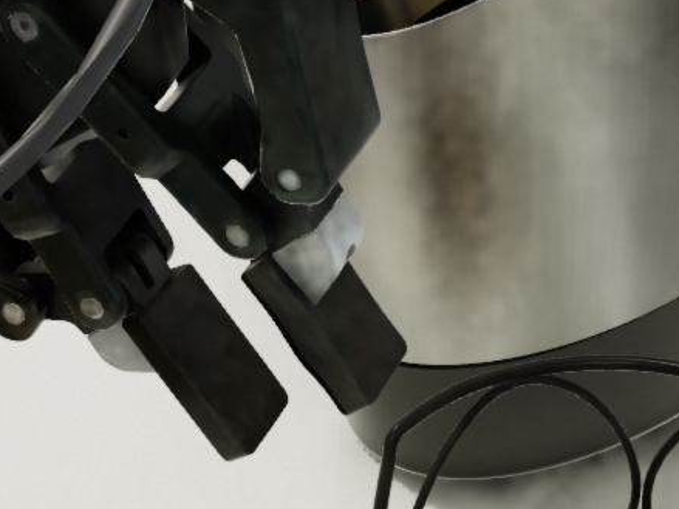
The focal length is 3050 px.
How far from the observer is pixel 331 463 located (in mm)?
766

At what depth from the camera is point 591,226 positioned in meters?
0.711

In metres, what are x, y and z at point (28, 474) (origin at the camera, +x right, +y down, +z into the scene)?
(-0.079, 0.055, 0.771)

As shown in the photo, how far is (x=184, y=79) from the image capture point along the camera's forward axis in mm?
602

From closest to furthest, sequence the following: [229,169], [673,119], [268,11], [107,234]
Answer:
[268,11], [107,234], [673,119], [229,169]

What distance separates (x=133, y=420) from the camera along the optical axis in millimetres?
787

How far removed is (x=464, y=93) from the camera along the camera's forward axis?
677 millimetres

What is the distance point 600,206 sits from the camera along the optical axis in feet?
2.326

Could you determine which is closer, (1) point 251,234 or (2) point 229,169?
(1) point 251,234

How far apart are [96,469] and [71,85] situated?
0.370m

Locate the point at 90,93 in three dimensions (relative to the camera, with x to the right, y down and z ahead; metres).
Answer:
(-0.034, -0.022, 0.411)

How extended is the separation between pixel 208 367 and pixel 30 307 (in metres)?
0.038

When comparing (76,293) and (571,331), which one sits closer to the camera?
(76,293)

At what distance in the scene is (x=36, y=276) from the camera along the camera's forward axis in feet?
2.039

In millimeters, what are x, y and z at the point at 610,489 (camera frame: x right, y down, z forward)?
(66, 58, 750)

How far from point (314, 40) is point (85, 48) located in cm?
4.4

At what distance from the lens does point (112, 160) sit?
61.8 cm

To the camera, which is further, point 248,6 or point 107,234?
point 107,234

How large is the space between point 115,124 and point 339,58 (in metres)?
0.044

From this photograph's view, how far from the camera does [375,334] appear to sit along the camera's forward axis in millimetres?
609

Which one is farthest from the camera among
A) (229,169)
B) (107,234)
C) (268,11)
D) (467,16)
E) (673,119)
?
(229,169)

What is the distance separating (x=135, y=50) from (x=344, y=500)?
0.678 ft

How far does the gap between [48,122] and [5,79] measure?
0.611 feet
